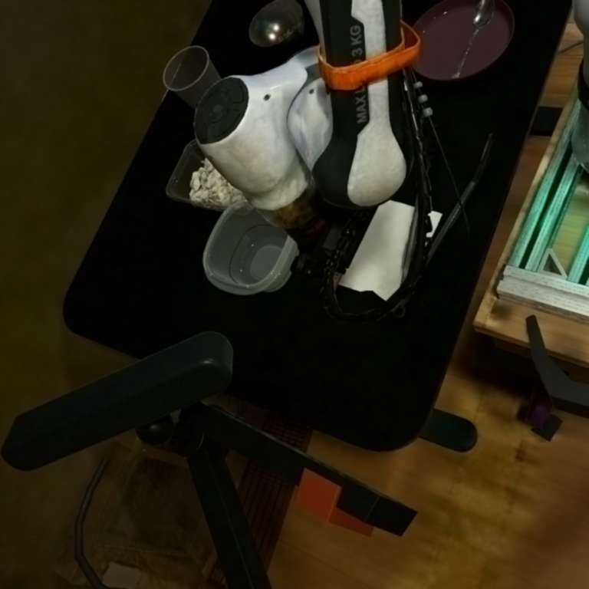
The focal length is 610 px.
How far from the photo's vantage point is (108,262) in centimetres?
126.3

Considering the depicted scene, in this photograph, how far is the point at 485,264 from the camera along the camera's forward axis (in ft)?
5.568

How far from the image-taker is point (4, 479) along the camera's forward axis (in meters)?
1.275

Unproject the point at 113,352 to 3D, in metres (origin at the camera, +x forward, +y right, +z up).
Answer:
(1.446, -0.428, -0.137)

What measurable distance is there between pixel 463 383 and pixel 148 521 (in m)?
0.878

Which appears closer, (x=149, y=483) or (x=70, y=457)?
(x=70, y=457)

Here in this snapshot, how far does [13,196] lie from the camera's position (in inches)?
44.98

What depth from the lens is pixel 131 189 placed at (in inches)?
51.77

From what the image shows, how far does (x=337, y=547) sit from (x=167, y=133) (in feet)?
3.616

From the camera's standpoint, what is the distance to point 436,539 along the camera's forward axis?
1493 millimetres

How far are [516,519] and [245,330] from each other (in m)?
0.850

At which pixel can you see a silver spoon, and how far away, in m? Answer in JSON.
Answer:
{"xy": [480, 17], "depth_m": 1.091}

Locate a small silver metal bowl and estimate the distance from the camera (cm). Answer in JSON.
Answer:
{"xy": [266, 36], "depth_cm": 128.6}

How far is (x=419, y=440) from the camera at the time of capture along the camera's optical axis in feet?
5.237

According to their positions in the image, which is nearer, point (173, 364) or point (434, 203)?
point (173, 364)

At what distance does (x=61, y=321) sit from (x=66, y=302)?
2.17 inches

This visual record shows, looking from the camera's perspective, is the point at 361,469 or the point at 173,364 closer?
the point at 173,364

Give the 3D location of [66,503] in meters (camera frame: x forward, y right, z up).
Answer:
(1.436, -0.534, -0.489)

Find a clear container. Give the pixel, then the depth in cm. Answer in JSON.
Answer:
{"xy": [181, 172], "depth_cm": 119.0}

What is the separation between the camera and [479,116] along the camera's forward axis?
1024 millimetres
